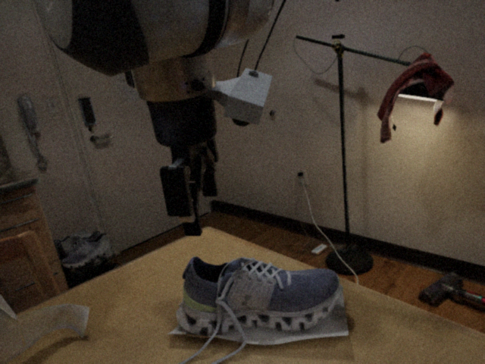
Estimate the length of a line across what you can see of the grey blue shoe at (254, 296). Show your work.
Real size ≈ 24.2 cm
Endpoints: (183, 295), (337, 298)
Apparent size = √((337 - 183)² + (298 - 295)²) = 154 px
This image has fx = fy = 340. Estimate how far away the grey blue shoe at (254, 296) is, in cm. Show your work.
Depth = focal length · real size / apparent size = 340 · 24.2 / 154 = 53.4 cm
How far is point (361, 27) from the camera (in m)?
1.787
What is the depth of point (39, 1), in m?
0.212
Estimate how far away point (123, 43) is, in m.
0.215
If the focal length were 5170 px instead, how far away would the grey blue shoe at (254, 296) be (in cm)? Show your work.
Depth = focal length · real size / apparent size = 5170 · 24.2 / 154 = 812.4 cm
